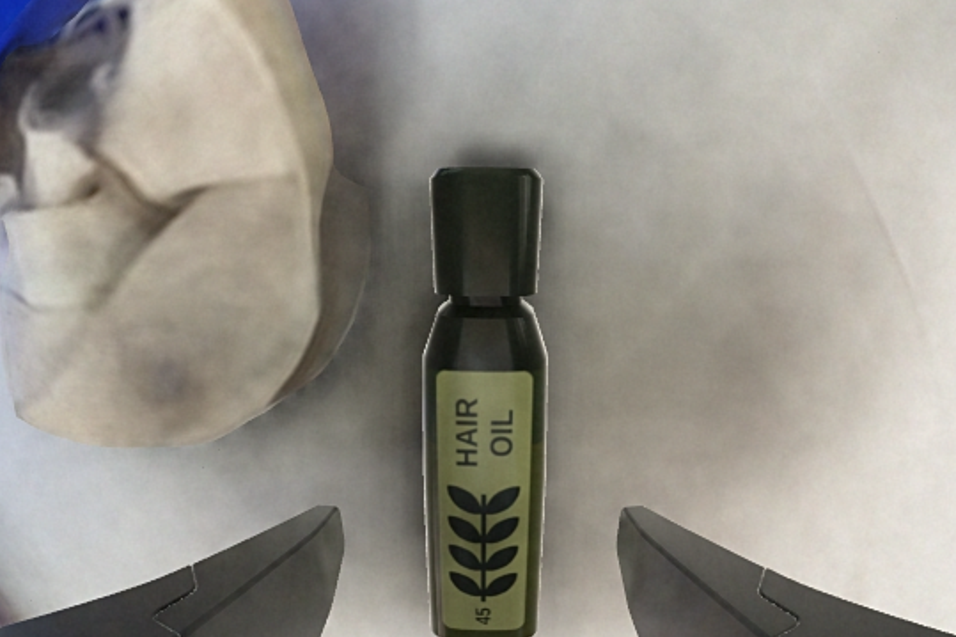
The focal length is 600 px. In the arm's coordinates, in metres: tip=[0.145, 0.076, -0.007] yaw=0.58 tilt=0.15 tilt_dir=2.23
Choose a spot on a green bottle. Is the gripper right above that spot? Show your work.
Green bottle: pixel (504, 440)
Going straight down, the gripper lands at: (482, 489)
Error right in the image ≈ 0.004 m
Error up in the image ≈ 0.012 m
Image right, in the arm's axes = (cos(yaw), sin(yaw)) = (cos(0.58), sin(0.58)) = (0.836, 0.548)
Image up, in the arm's axes = (-sin(yaw), cos(yaw)) = (-0.548, 0.836)
Move = error right × image right + error up × image up = 0.004 × (0.836, 0.548) + 0.012 × (-0.548, 0.836) = (-0.003, 0.012) m
New position = tip + move = (0.145, 0.076) + (-0.003, 0.012) = (0.142, 0.088) m
Length of the move = √((-0.003)² + 0.012²) = 0.012 m
Lined up (within 0.02 m)? 0.012 < 0.02, so yes
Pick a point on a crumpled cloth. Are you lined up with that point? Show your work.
Crumpled cloth: pixel (254, 256)
Going straight down, the gripper lands at: (482, 489)
Error right in the image ≈ -0.040 m
Error up in the image ≈ 0.050 m
Image right, in the arm's axes = (cos(yaw), sin(yaw)) = (cos(0.58), sin(0.58)) = (0.836, 0.548)
Image up, in the arm's axes = (-sin(yaw), cos(yaw)) = (-0.548, 0.836)
Move = error right × image right + error up × image up = -0.040 × (0.836, 0.548) + 0.050 × (-0.548, 0.836) = (-0.061, 0.020) m
New position = tip + move = (0.145, 0.076) + (-0.061, 0.020) = (0.084, 0.096) m
Length of the move = √((-0.061)² + 0.020²) = 0.064 m
Lined up (within 0.02 m)? 0.064 ≥ 0.02, so no
